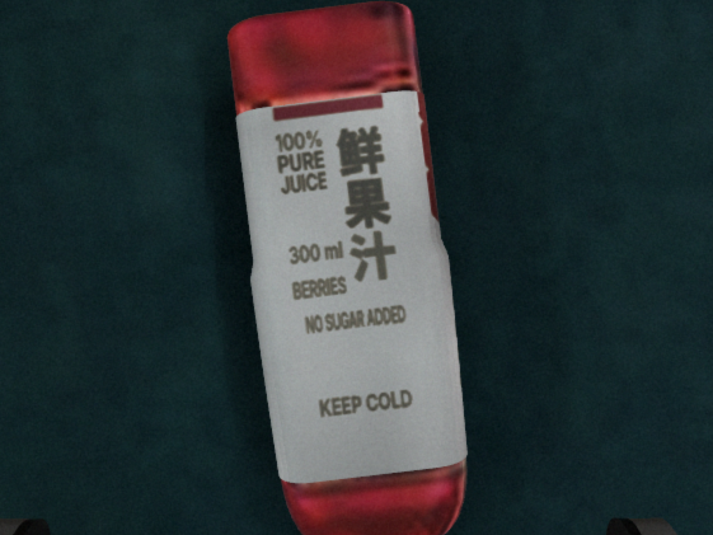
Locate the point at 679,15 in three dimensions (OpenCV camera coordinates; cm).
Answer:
(12.1, -9.5, 22.9)

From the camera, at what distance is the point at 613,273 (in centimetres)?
23.2

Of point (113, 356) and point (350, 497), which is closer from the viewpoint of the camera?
point (350, 497)

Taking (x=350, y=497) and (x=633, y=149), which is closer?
(x=350, y=497)

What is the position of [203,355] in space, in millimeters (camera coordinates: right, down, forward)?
(-58, 33, 229)

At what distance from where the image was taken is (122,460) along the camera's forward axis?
23.0cm

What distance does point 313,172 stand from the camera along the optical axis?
171 mm

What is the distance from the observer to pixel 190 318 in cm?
22.9

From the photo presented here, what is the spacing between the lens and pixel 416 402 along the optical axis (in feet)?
0.57

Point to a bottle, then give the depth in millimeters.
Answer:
[383, 505], 175 millimeters

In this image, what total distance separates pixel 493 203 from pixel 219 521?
15.9cm

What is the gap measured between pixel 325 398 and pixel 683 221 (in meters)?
0.15

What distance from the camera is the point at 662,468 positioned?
0.769 feet

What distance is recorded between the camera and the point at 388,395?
0.17 meters

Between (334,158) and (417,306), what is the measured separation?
0.05 m

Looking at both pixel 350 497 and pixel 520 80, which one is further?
pixel 520 80

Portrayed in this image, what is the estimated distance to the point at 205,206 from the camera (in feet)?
0.75

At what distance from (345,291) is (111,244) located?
0.350ft
